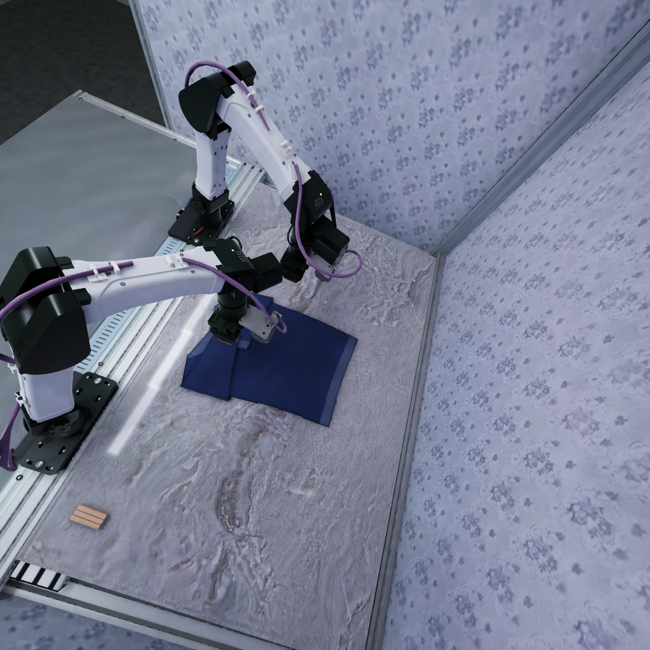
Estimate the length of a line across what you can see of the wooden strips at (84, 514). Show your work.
True size ≈ 5.9 cm
Opposite edges: (74, 511), (103, 521)
Apparent size = sqrt((103 - 74)^2 + (521 - 511)^2) = 31 px
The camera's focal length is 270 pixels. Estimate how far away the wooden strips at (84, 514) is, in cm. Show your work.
Depth = focal length * true size / apparent size = 270 * 5.9 / 31 = 51.4 cm
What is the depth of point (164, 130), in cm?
97.4
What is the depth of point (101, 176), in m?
0.839
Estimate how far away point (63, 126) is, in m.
0.875
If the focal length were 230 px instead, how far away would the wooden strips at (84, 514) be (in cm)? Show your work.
Depth = focal length * true size / apparent size = 230 * 5.9 / 31 = 43.8 cm
